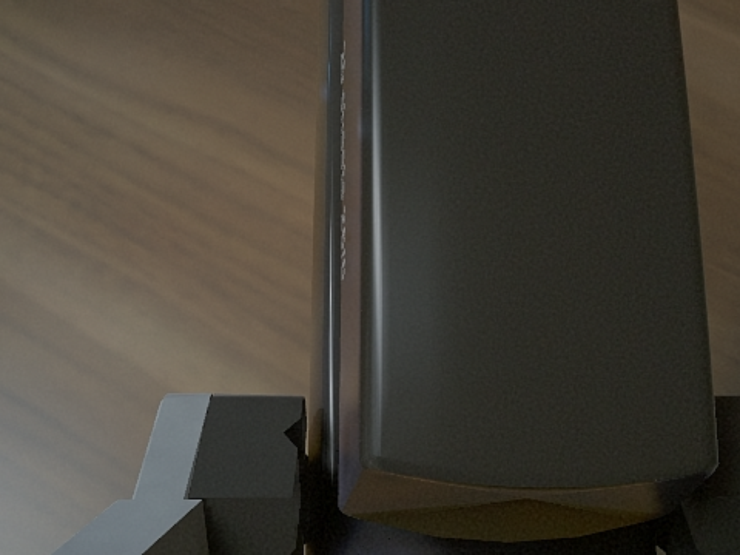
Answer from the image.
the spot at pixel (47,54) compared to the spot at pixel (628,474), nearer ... the spot at pixel (628,474)
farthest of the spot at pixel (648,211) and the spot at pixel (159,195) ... the spot at pixel (159,195)
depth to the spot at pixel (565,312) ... 3.1 inches
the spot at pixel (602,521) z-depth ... 3.6 inches
